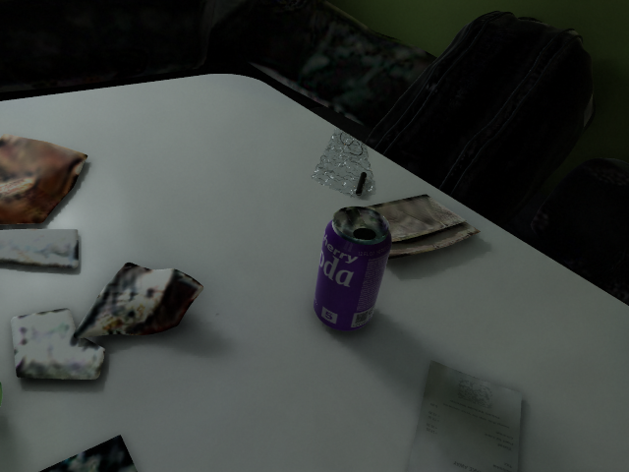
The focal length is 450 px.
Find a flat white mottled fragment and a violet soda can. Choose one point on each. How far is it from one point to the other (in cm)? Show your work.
Flat white mottled fragment: pixel (41, 330), depth ≈ 42.8 cm
Violet soda can: pixel (355, 285), depth ≈ 42.8 cm
Difference in the image plane ≈ 29.9 cm
Depth difference = 42.8 − 42.8 = 0.0 cm
Straight-line distance = √(difference in the image plane² + depth difference²) = √(29.9² + 0.0²) = 29.9 cm
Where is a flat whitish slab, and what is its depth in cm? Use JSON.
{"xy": [28, 247], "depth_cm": 51.9}
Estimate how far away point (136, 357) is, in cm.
42.5
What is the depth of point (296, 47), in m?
1.515
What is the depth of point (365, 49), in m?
1.332
